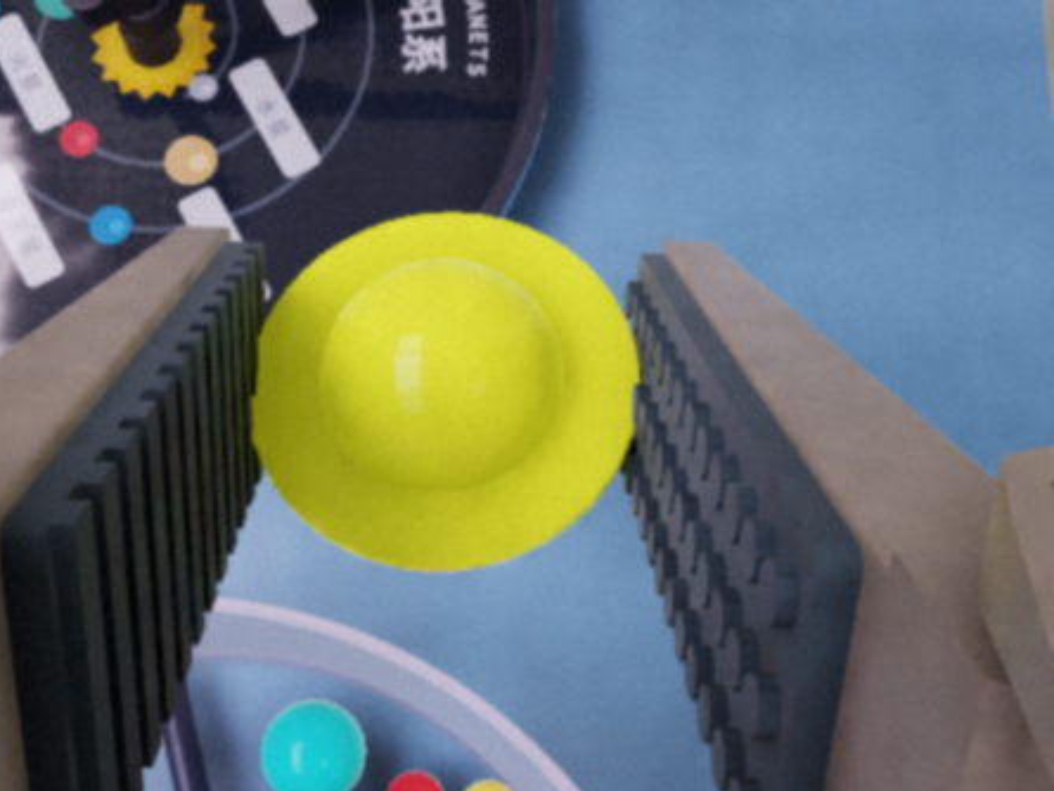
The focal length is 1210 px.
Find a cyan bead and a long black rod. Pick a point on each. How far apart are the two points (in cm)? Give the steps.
Cyan bead: pixel (309, 759), depth ≈ 15.8 cm
Long black rod: pixel (183, 780), depth ≈ 16.6 cm
Gap in the image plane ≈ 1.9 cm
Depth gap = 16.6 - 15.8 = 0.8 cm
Distance = √(gap in the image plane² + depth gap²) = √(1.9² + 0.8²) = 2.1 cm
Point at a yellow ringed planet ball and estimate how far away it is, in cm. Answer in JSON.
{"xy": [493, 432], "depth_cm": 8.9}
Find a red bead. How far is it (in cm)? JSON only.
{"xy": [415, 787], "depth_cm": 16.4}
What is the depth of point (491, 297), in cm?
9.0
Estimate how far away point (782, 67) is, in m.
0.199
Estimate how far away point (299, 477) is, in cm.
9.4
